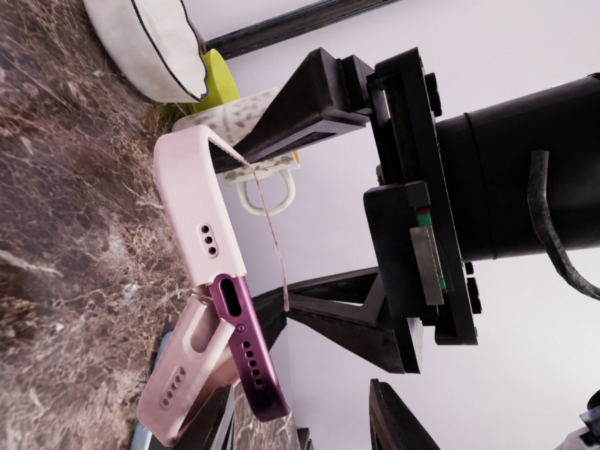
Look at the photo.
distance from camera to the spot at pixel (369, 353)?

4.9 inches

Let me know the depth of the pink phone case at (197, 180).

2.4 inches

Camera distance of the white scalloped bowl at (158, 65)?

9.9 inches

